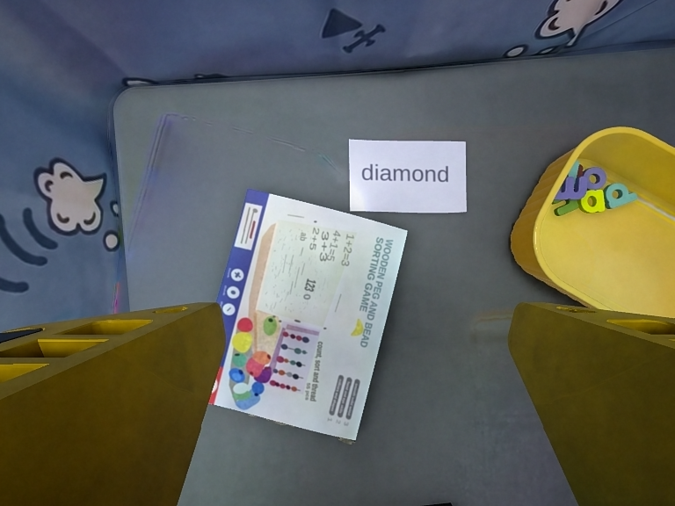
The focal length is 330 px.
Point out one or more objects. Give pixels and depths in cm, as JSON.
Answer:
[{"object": "white word card", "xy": [409, 179], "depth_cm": 35.3}, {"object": "toy game box", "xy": [306, 306], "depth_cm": 32.1}]

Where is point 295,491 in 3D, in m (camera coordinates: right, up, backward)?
(-0.044, -0.254, -0.352)

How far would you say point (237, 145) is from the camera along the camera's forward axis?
356 mm

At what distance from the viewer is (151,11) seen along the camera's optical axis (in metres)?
0.267

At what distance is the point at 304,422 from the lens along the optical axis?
0.320 metres

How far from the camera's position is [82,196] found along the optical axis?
31.7 cm

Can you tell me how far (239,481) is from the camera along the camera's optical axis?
0.352 meters

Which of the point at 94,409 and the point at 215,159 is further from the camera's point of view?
the point at 215,159

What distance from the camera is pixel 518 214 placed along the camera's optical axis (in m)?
0.355

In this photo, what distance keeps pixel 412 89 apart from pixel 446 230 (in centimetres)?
15.6

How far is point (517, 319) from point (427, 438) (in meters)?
0.327

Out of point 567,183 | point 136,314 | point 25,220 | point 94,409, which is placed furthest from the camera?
point 567,183

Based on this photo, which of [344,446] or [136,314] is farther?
[344,446]

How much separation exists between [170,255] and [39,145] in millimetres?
140

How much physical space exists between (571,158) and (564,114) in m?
0.099

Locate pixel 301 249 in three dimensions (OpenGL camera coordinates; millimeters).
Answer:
(-35, 4, -322)

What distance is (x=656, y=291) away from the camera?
351 millimetres

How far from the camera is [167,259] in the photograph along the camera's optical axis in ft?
1.163
